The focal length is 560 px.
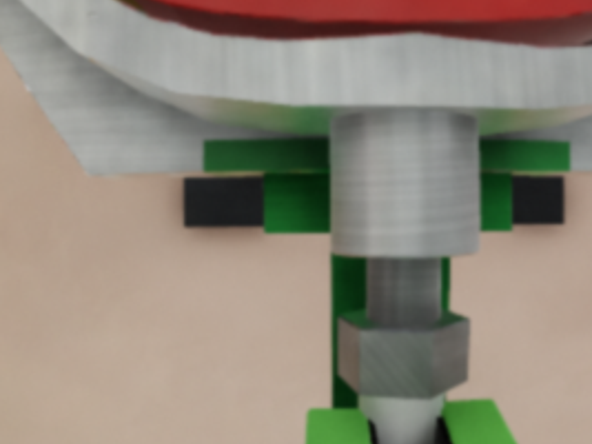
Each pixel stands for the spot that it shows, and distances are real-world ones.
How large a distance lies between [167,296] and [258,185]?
2.74 inches

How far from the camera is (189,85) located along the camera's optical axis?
62mm

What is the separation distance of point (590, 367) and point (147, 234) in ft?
0.758

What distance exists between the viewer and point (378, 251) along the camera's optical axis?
6.5cm

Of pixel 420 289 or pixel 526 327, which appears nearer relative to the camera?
pixel 420 289

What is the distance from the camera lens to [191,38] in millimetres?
62

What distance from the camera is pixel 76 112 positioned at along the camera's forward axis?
0.291ft

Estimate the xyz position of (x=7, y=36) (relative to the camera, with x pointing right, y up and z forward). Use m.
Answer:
(-0.053, 0.033, 0.089)

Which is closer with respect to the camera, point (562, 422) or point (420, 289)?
point (420, 289)

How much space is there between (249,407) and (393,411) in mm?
206

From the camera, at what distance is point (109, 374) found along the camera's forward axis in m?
0.265

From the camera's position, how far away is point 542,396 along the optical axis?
0.254 meters

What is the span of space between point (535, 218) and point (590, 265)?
0.044 metres

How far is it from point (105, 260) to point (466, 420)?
22.7 cm

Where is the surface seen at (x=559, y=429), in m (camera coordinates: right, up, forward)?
(0.135, -0.107, 0.254)

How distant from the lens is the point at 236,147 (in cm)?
8.8

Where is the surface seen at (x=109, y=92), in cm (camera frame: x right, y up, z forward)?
(-3.1, 2.1, 8.8)

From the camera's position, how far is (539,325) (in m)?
0.253

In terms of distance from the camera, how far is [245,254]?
0.852ft

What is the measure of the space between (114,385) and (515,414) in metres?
0.202
